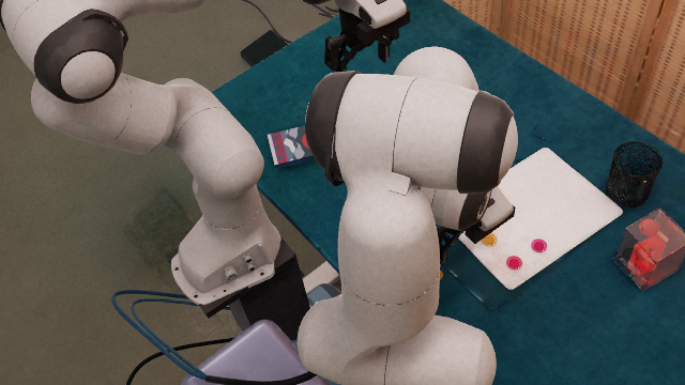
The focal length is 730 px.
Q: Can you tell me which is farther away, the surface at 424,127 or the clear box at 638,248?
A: The clear box at 638,248
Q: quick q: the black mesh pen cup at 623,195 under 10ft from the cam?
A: Yes
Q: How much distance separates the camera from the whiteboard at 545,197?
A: 4.9ft
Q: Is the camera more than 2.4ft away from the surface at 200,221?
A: Yes
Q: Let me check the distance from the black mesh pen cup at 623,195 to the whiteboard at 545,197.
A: 0.5ft
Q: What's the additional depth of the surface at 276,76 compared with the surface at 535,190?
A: 1.0ft
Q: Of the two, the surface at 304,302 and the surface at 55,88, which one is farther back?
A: The surface at 304,302
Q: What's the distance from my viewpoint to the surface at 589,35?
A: 6.7ft
